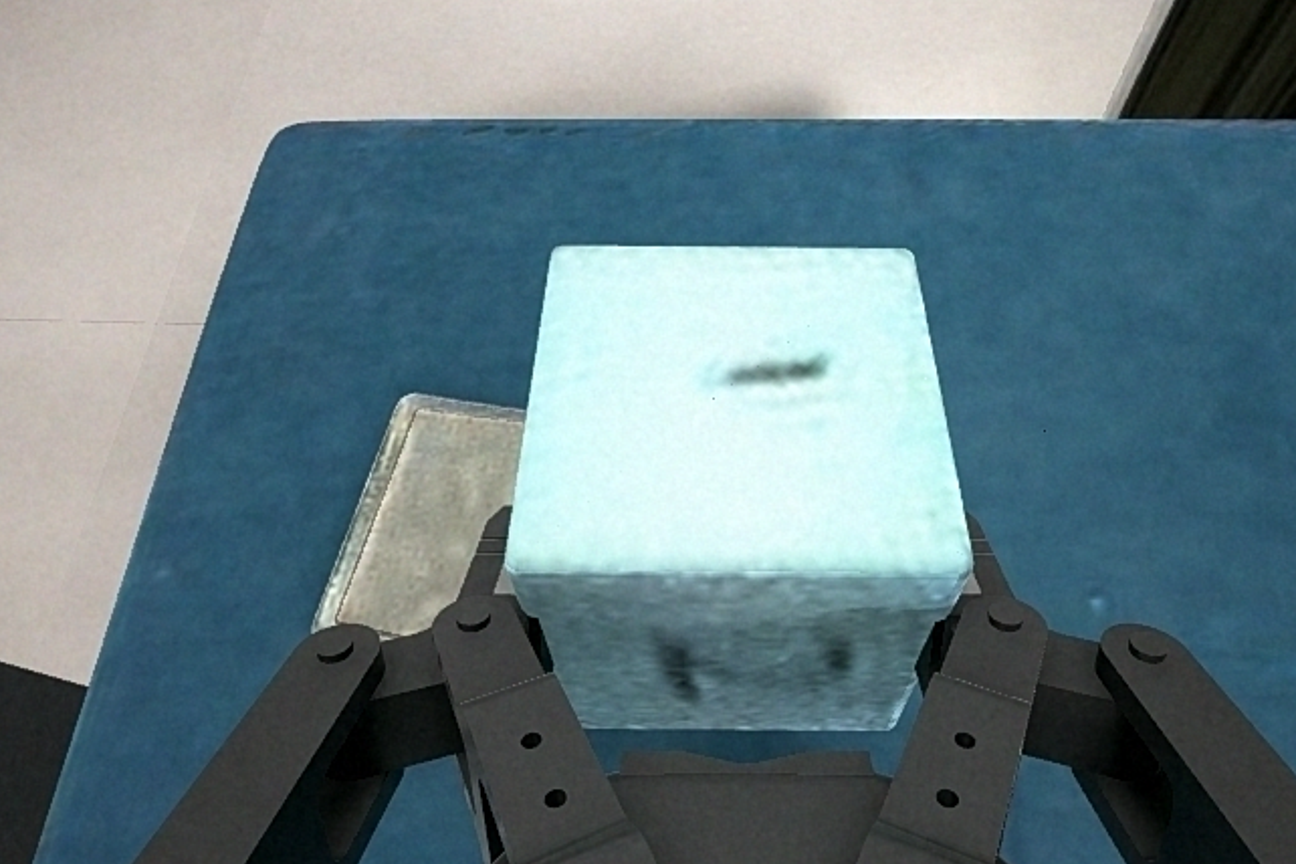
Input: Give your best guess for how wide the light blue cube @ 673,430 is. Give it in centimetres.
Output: around 6.7 cm
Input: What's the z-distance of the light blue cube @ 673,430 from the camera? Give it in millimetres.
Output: around 143 mm
